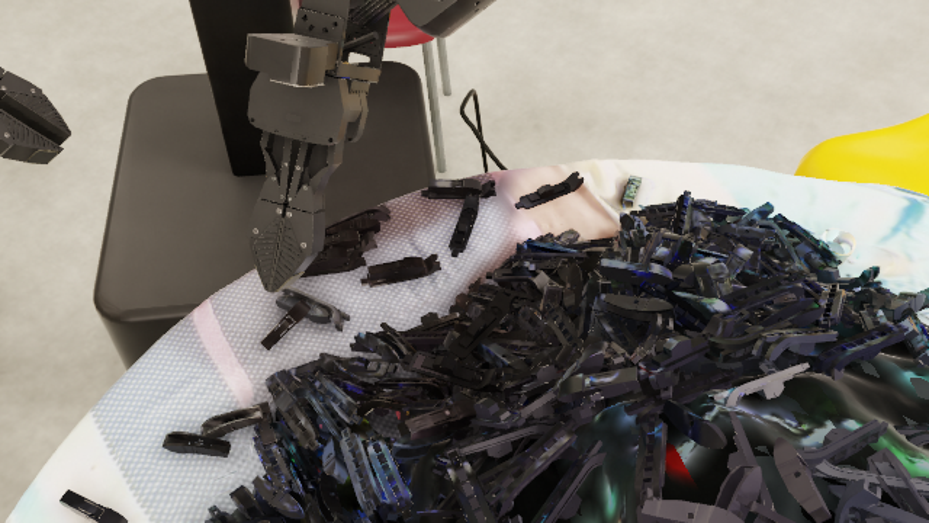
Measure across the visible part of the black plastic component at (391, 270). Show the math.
Actual span ~ 5.2 cm
Endpoints: (370, 275), (424, 263)
Span in the image = sqrt((424 - 370)**2 + (275 - 263)**2) = 55 px
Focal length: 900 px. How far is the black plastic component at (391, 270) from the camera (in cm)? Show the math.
Depth = focal length * actual span / span in the image = 900 * 5.2 / 55 = 85.1 cm
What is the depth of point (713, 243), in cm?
82.4
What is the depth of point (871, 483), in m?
0.49
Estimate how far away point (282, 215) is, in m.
0.74
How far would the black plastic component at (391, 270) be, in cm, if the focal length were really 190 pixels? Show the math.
Depth = focal length * actual span / span in the image = 190 * 5.2 / 55 = 18.0 cm
